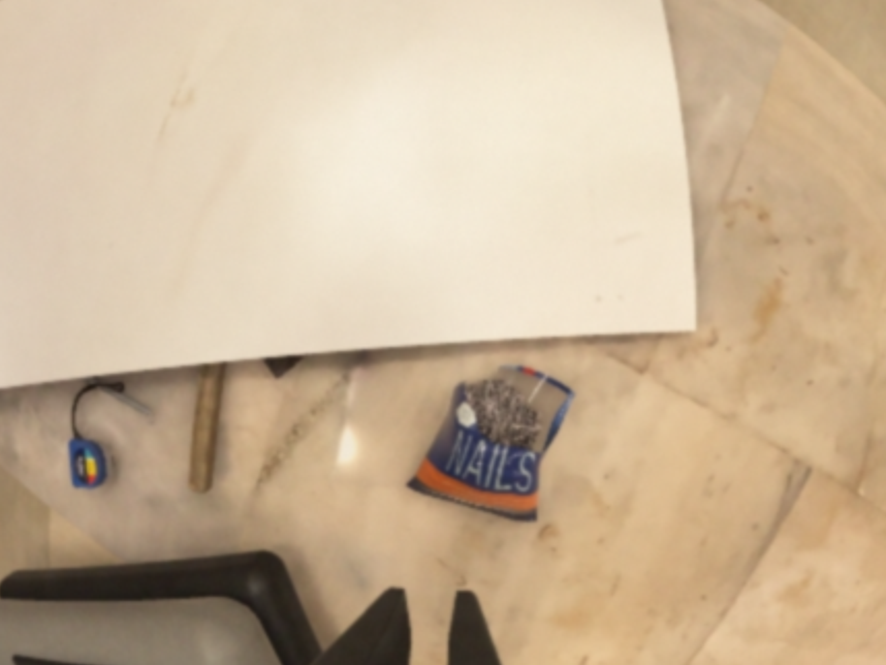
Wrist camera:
The arm brings its fingertips to the large white board at (325, 93) by translating the gripper 13.5 centimeters to the left, 18.1 centimeters up and 37.1 centimeters forward.
The sideways correction needed to align the end effector with the blue nail packet at (490, 465) is 1.0 centimeters to the right.
Ignoring sideways offset, the blue nail packet at (490, 465) is ahead of the fingertips along the approach axis by 31.3 centimeters.
The gripper is lined up with pixel (614, 244) once it moves 12.3 centimeters to the right and 3.8 centimeters up.
